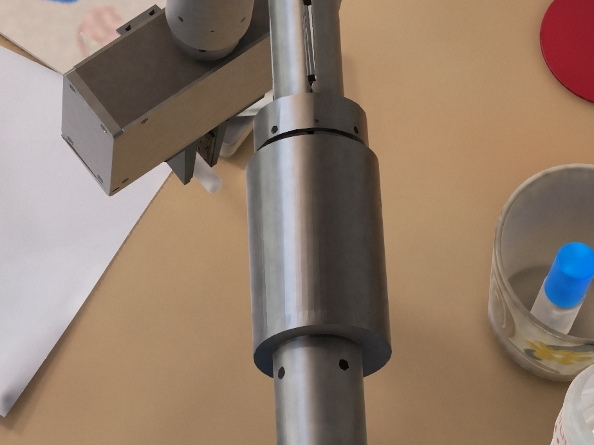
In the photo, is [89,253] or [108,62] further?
[89,253]

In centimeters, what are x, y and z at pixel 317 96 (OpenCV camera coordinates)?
(0.9, -5.5, 122.2)

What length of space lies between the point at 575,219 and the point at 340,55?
0.409 m

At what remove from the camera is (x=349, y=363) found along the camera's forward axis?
1170mm

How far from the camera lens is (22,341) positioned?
1.602m

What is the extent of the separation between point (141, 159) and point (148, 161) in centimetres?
1.3

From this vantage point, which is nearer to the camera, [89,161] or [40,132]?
[89,161]

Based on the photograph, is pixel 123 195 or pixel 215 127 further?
pixel 123 195

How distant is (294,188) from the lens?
1197 millimetres

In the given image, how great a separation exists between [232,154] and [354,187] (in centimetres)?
47.7

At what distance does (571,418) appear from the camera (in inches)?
57.18

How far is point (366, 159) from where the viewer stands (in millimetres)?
1215

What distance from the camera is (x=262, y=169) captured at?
1.211 meters

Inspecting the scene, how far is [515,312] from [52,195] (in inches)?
11.46

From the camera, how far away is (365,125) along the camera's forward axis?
123.7cm

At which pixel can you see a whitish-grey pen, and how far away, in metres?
(201, 172), 1.571 metres

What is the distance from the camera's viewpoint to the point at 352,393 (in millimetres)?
1164

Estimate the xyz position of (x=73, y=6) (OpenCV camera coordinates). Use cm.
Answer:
(-13.7, -13.2, 170.9)
